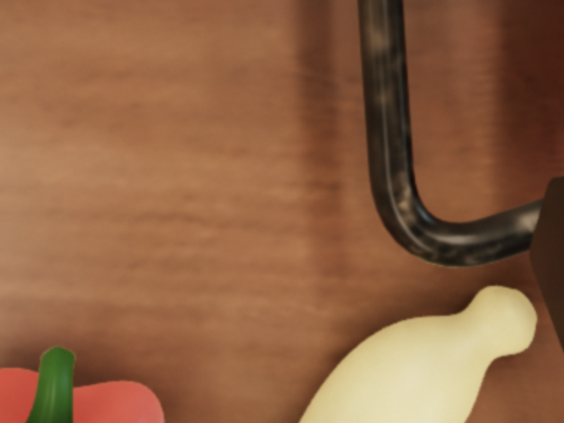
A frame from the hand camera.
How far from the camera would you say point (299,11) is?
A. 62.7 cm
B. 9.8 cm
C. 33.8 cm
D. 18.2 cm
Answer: D
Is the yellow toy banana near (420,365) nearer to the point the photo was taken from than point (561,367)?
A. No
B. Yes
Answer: B
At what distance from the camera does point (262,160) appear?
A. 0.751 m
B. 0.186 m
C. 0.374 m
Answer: B
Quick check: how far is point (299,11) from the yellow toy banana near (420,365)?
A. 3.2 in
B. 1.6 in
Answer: A
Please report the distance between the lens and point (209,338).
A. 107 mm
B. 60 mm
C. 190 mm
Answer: C
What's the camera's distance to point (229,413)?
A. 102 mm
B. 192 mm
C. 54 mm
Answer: B
